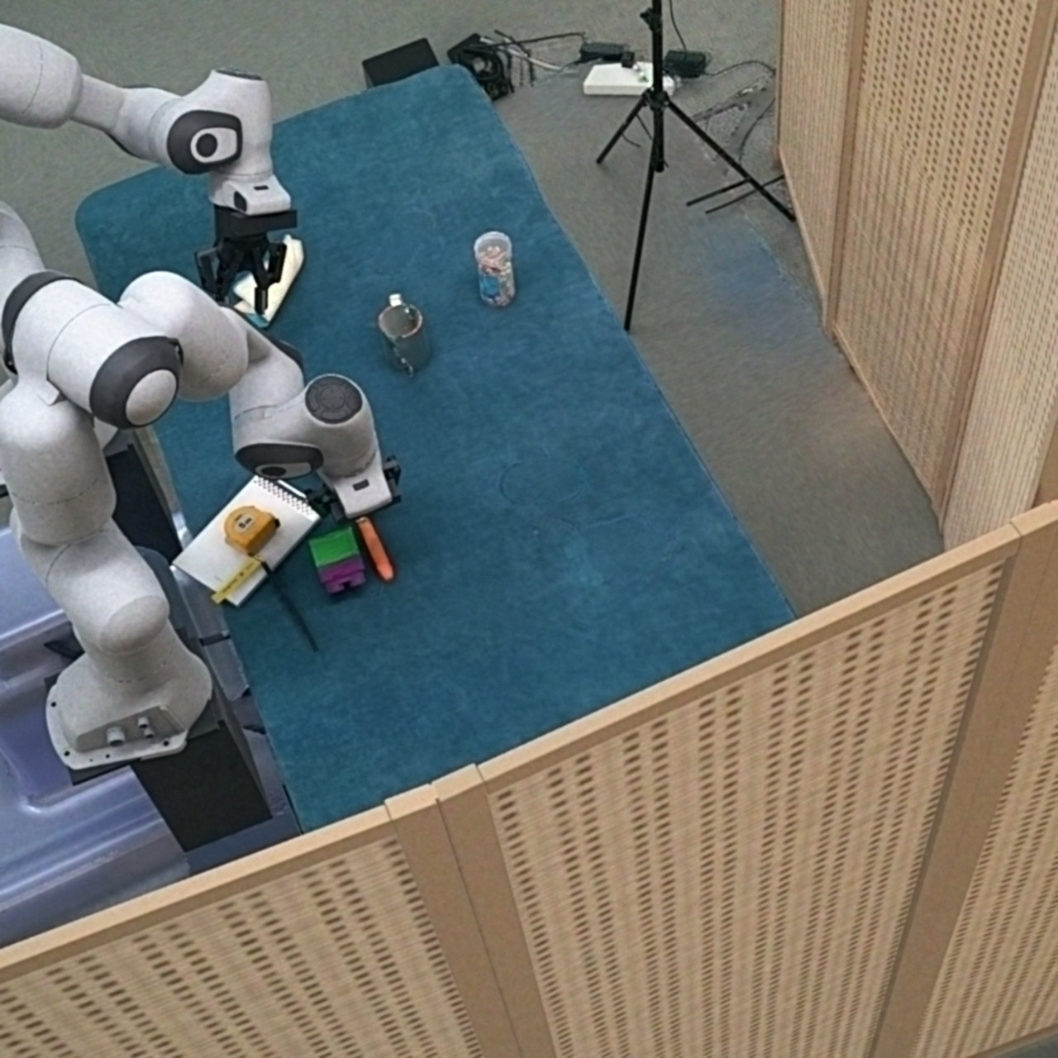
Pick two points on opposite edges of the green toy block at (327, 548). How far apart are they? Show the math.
Physical size: about 6.1 cm
Edges: (312, 553), (355, 540)
Size in pixels = sqrt((355 - 312)^2 + (553 - 540)^2) = 45 px
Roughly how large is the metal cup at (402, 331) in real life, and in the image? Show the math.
Physical size: about 12.1 cm
Edges: (393, 294), (412, 372)
Size in pixels = sqrt((412 - 393)^2 + (372 - 294)^2) = 80 px
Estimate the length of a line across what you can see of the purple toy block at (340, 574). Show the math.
Physical size: about 6.1 cm
Edges: (321, 581), (364, 567)
Size in pixels = sqrt((364 - 321)^2 + (581 - 567)^2) = 45 px
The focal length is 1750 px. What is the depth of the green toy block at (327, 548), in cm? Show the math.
Depth = focal length * physical size / size in pixels = 1750 * 6.1 / 45 = 237.2 cm
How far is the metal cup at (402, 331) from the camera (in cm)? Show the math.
Depth = focal length * physical size / size in pixels = 1750 * 12.1 / 80 = 264.7 cm
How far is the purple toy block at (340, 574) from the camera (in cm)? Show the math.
Depth = focal length * physical size / size in pixels = 1750 * 6.1 / 45 = 237.2 cm
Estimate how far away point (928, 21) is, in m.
2.641
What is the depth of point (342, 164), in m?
2.890
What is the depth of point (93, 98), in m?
2.306
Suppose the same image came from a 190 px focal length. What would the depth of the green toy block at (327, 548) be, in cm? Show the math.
Depth = focal length * physical size / size in pixels = 190 * 6.1 / 45 = 25.8 cm
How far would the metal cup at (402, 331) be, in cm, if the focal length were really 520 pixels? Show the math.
Depth = focal length * physical size / size in pixels = 520 * 12.1 / 80 = 78.7 cm
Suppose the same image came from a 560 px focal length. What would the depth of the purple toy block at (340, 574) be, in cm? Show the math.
Depth = focal length * physical size / size in pixels = 560 * 6.1 / 45 = 75.9 cm
